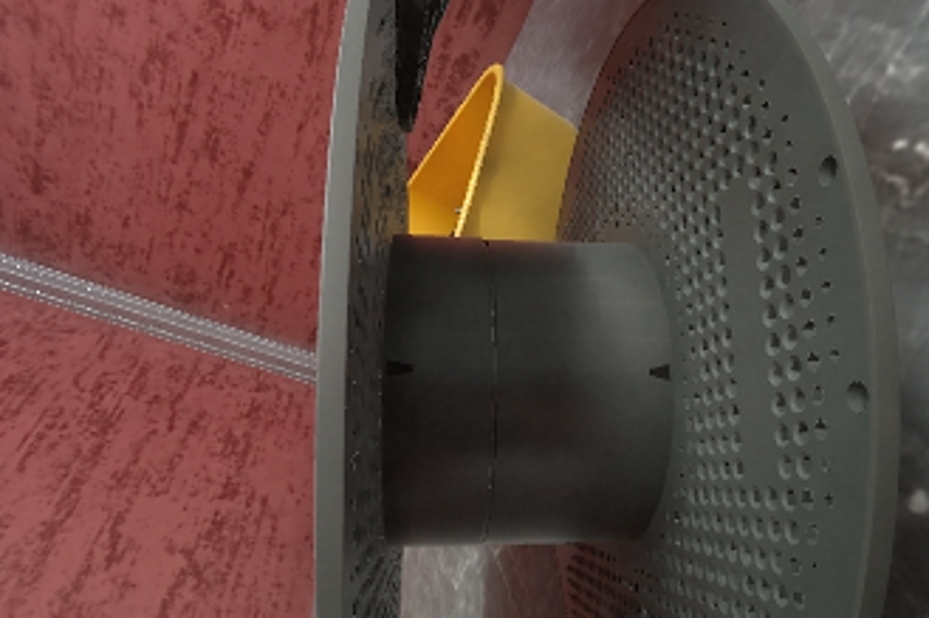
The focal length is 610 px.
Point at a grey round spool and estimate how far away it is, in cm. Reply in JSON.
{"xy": [712, 404], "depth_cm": 11.2}
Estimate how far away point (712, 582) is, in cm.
11.1
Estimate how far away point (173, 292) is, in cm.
84.4
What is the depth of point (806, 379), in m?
0.084
